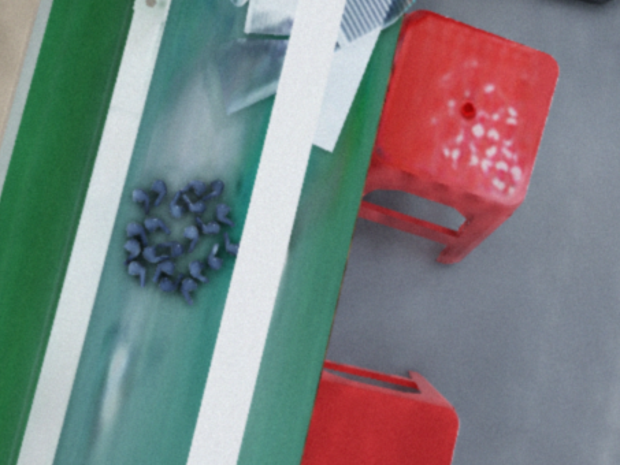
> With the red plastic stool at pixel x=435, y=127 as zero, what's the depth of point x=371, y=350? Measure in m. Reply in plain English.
Depth difference is 0.48 meters.
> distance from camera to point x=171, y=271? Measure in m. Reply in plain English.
1.25 meters or so.
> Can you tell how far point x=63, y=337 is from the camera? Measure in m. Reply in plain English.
About 1.23 meters.
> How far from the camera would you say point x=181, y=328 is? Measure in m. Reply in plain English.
1.26 meters or so.
